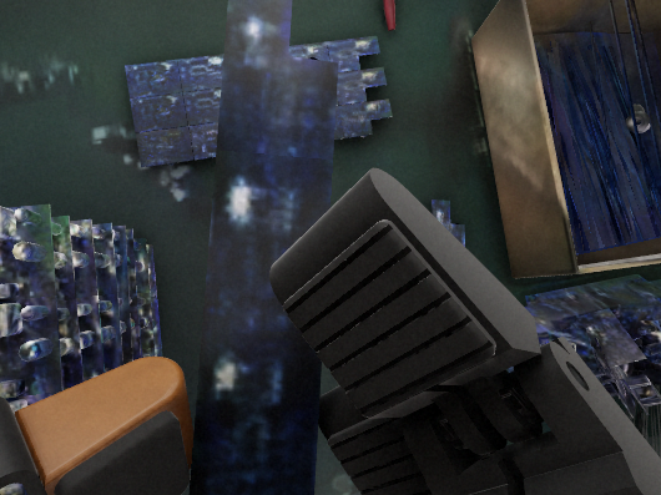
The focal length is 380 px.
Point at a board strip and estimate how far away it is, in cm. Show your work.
Position in the image: (346, 125)
Opposite edges: (360, 102), (364, 137)
Apparent size = sqrt((364 - 360)**2 + (137 - 102)**2) = 35 px
Actual size ~ 2.9 cm
Distance from the camera = focal length * actual size / apparent size = 380 * 2.9 / 35 = 31.5 cm
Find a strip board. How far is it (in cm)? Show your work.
Position in the image: (152, 151)
Opposite edges: (138, 151), (191, 144)
Apparent size = sqrt((191 - 138)**2 + (151 - 144)**2) = 53 px
Actual size ~ 4.1 cm
Distance from the camera = focal length * actual size / apparent size = 380 * 4.1 / 53 = 29.4 cm
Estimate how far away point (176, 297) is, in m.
0.296
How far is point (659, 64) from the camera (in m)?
0.347
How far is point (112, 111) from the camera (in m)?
0.305
